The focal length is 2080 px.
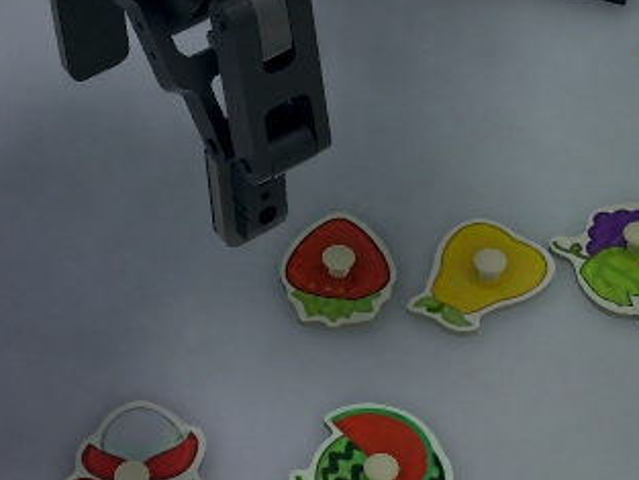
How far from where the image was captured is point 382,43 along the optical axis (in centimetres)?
95.4

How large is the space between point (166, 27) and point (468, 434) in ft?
0.94

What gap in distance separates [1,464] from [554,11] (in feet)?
1.15

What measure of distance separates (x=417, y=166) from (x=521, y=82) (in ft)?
0.24

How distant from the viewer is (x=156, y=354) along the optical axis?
0.83 meters

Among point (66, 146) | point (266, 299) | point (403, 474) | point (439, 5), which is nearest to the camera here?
point (403, 474)

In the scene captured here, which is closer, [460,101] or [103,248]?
[103,248]

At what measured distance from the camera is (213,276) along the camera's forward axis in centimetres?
85.6

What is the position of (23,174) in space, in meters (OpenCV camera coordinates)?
(-0.128, -0.028, 0.895)

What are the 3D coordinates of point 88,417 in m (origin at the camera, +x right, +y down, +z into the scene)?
(-0.089, 0.069, 0.806)

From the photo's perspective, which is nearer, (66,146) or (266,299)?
(266,299)

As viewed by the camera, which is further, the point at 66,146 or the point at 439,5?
the point at 439,5

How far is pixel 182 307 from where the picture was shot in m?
0.84

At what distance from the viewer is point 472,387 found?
2.686 ft

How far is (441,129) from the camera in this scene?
0.92 m

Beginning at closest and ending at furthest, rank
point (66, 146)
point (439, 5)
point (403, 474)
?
point (403, 474) < point (66, 146) < point (439, 5)

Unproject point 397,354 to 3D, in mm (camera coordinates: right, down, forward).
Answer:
(31, 45, 830)

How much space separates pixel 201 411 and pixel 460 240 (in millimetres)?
137

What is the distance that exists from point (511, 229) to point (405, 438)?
122 millimetres

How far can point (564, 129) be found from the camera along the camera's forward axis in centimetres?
91.7

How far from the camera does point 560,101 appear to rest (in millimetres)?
930

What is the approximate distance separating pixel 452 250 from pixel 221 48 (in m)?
0.34

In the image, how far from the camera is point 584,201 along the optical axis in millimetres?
888
